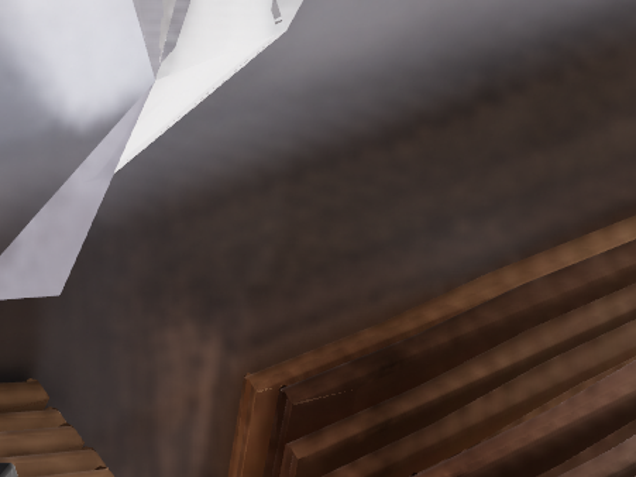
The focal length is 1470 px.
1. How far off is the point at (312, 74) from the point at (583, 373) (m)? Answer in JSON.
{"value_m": 0.155}
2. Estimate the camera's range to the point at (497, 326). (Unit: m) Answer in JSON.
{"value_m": 0.463}
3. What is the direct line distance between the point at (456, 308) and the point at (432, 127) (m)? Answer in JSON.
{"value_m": 0.074}
